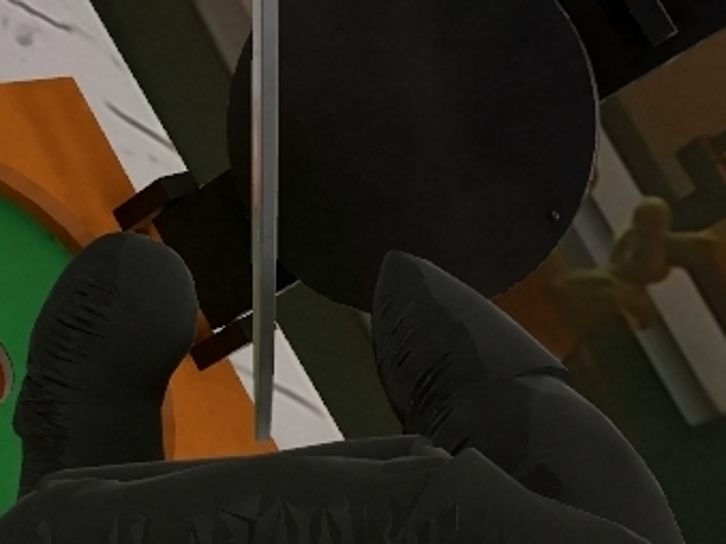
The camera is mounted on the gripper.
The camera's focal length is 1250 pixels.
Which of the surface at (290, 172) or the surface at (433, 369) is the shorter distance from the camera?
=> the surface at (433, 369)
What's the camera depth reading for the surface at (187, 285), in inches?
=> 6.9 inches
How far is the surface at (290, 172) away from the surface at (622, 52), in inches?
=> 3.7 inches
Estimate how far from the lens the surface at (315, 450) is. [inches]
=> 4.3 inches
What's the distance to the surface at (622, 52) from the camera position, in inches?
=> 13.2 inches
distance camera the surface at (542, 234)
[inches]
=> 13.1 inches
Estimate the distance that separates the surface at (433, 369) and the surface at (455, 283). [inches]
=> 0.6 inches
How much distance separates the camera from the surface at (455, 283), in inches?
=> 7.0 inches
